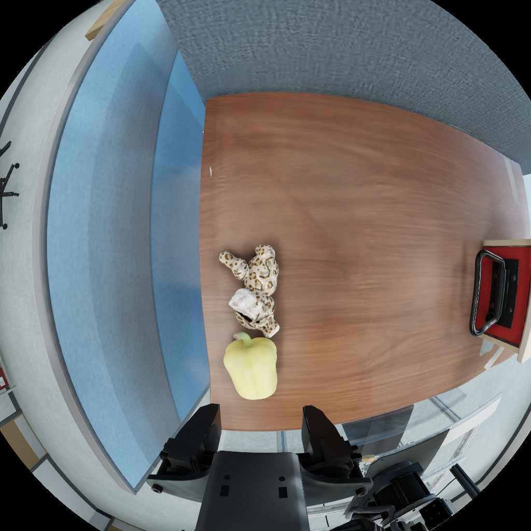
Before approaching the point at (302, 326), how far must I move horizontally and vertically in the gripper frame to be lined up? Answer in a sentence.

Move 3.8 cm right and 3.5 cm up.

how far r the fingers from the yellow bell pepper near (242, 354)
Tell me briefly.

5.5 cm from the fingertips.

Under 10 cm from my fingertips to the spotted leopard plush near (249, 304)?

Yes

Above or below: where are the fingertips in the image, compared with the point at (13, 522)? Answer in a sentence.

In the image, the fingertips are above the point at (13, 522).

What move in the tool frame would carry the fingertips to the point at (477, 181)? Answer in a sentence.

Go 30.8 cm right, 21.5 cm up and 7.9 cm forward.

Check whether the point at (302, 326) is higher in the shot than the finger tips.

Yes.

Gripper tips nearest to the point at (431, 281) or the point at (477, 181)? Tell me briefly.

The nearer one: the point at (431, 281).

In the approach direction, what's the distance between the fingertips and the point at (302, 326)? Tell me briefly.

8.5 cm forward.

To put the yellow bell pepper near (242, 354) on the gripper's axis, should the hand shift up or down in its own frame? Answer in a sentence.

Move the gripper up.

